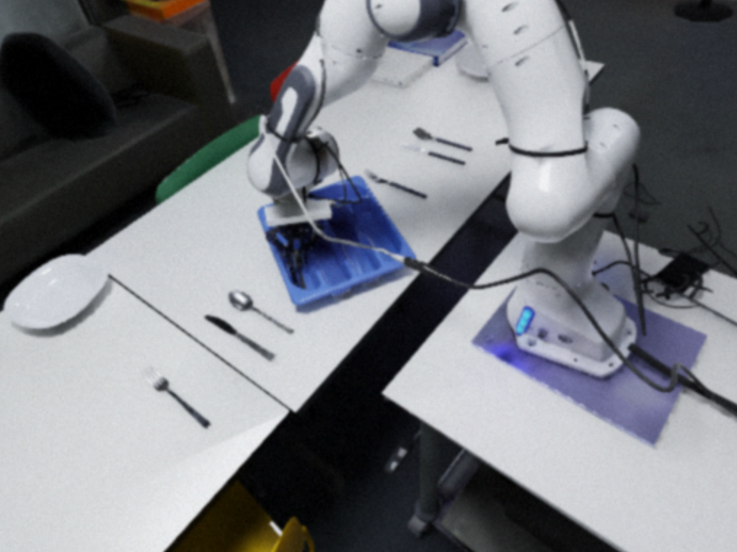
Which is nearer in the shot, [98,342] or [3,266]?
[98,342]

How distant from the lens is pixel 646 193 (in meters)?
2.321

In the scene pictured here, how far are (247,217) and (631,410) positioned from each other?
3.167ft

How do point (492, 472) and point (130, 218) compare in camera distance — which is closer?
point (492, 472)

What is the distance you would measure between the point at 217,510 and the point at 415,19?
1.031 m

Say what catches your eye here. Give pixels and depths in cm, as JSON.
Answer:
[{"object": "white bowl", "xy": [61, 301], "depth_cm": 120.2}]

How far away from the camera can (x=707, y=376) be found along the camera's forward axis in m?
0.889

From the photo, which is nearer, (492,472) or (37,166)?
(492,472)

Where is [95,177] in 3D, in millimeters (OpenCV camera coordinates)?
(-1194, -433, 2234)

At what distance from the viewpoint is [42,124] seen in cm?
237.9

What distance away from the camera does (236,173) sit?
148.3cm

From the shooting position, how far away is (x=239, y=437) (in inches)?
36.73

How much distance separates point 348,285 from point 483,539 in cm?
65.0

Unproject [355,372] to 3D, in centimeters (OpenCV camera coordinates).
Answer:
(-4.6, 33.9, 185.6)

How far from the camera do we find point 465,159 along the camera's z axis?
4.642ft

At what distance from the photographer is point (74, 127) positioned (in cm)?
232.2

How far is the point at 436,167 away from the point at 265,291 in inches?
23.00

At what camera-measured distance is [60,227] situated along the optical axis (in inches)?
86.91
